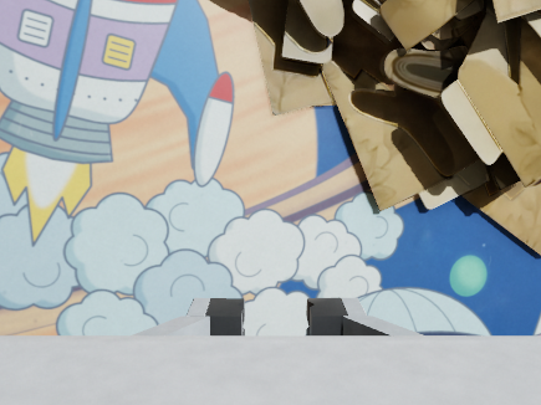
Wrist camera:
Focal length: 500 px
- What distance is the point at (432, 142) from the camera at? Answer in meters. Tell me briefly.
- I'd estimate 0.234 m.
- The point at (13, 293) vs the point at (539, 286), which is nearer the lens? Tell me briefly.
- Going with the point at (13, 293).
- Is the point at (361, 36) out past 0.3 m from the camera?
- No
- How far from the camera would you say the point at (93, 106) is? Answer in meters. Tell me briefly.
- About 0.202 m.
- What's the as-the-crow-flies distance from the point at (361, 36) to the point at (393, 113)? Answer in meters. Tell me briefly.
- I get 0.037 m.
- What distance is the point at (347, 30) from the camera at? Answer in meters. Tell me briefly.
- Around 0.222 m.
